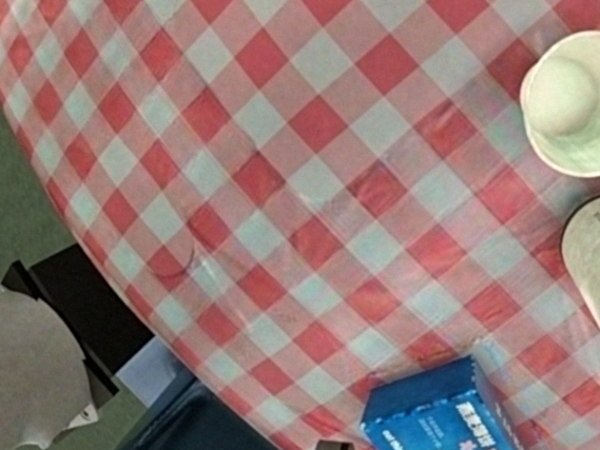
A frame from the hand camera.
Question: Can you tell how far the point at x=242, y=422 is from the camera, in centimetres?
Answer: Around 62.3 centimetres

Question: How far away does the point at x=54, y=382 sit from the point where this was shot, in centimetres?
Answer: Around 43.9 centimetres

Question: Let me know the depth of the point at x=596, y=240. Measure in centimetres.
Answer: Around 22.2 centimetres

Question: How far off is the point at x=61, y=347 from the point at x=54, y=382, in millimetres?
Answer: Around 37 millimetres

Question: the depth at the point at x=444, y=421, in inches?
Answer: Around 12.4 inches

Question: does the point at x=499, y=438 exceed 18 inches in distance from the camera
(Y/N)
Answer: N

